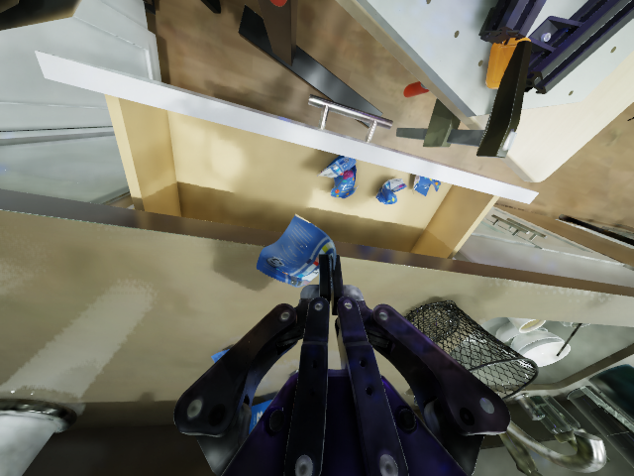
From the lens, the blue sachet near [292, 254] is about 0.140 meters away.
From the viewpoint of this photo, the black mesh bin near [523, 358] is 0.237 meters away.
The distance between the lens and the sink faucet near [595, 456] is 0.438 meters.
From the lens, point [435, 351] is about 0.086 meters away.
